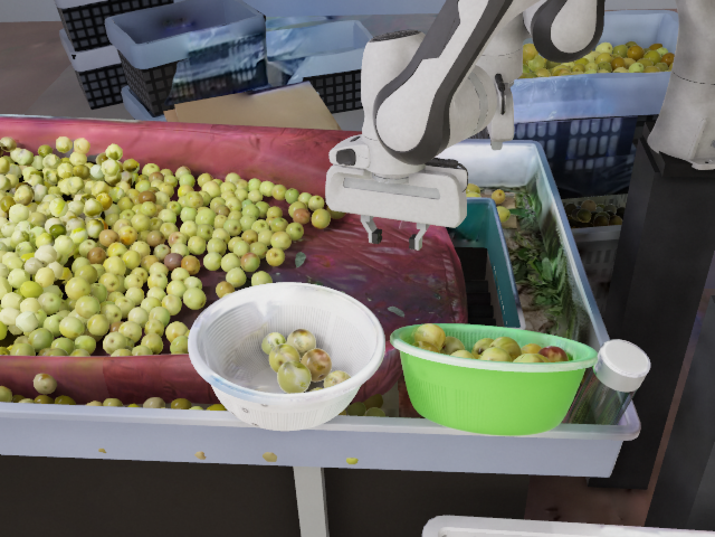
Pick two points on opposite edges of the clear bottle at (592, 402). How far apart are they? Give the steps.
Real size ≈ 6.2 cm
Edge pixels: (577, 394), (621, 417)
Size in the image = √((621 − 577)² + (417 − 394)²) = 50 px
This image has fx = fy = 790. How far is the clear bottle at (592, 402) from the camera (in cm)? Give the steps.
Depth = focal length × real size ÷ size in the image = 790 × 6.2 ÷ 50 = 98.0 cm
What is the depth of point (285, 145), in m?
1.611
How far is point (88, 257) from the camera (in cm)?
136.1
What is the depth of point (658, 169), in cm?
141.8
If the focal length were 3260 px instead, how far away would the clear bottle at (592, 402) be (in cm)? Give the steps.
Depth = focal length × real size ÷ size in the image = 3260 × 6.2 ÷ 50 = 404.2 cm
